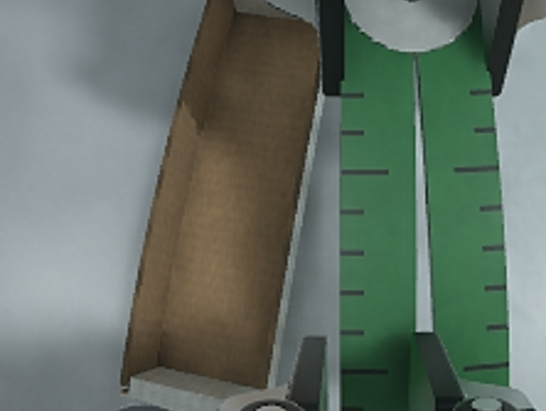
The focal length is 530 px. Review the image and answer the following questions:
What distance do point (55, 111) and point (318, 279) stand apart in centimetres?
15.9

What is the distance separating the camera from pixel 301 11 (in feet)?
0.399

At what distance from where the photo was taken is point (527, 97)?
22.7 cm

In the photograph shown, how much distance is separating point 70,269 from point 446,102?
0.624 feet

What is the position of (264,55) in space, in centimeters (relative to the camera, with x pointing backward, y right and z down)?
(-24.6, -0.5, -7.1)

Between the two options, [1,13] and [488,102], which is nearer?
[488,102]

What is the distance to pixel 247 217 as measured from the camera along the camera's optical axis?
232mm

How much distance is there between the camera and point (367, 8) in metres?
0.133

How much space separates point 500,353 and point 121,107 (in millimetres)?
206

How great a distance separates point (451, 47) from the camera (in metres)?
0.129

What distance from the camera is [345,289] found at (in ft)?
0.425

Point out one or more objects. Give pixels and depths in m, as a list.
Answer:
- ruler [392,25]: 0.131 m

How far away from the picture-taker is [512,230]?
217mm

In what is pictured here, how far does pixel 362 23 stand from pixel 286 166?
10.7 centimetres

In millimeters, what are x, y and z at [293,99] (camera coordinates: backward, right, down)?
(-240, 9, -48)

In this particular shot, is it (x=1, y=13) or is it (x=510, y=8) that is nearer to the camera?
(x=510, y=8)

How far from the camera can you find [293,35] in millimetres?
246
